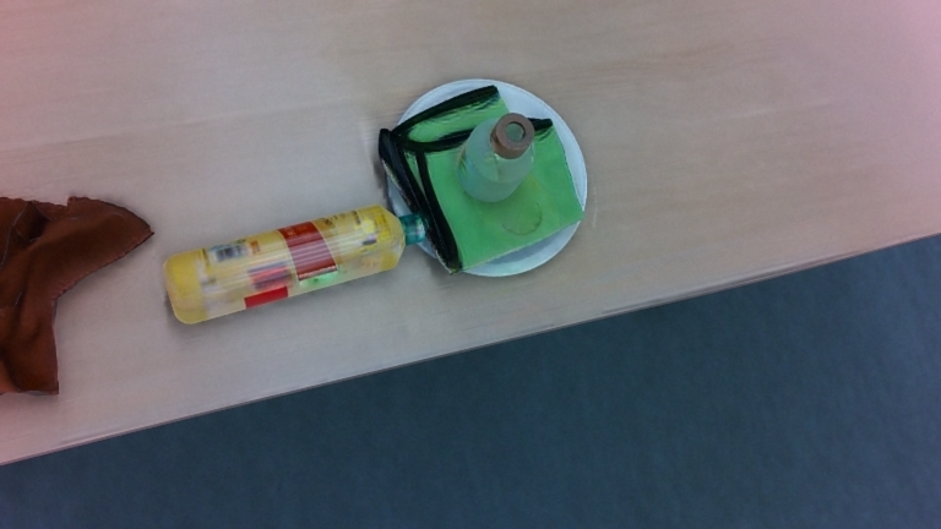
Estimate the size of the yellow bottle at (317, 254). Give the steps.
Actual size: about 20.7 cm
Edge pixels: (167, 293), (404, 233)
Size in pixels = sqrt((404 - 167)^2 + (293 - 233)^2) = 244 px
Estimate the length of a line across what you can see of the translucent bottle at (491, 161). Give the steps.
Actual size: about 6.3 cm
Edge pixels: (465, 142), (520, 183)
Size in pixels = sqrt((520 - 465)^2 + (183 - 142)^2) = 69 px
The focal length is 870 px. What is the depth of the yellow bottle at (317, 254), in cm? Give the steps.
Depth = focal length * actual size / size in pixels = 870 * 20.7 / 244 = 73.8 cm
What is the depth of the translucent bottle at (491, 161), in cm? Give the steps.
Depth = focal length * actual size / size in pixels = 870 * 6.3 / 69 = 79.4 cm
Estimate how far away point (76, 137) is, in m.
0.786
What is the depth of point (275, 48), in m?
0.851
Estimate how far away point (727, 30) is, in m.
0.980
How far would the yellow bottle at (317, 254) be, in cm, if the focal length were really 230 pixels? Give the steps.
Depth = focal length * actual size / size in pixels = 230 * 20.7 / 244 = 19.5 cm
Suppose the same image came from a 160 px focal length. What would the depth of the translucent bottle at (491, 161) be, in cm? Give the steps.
Depth = focal length * actual size / size in pixels = 160 * 6.3 / 69 = 14.6 cm
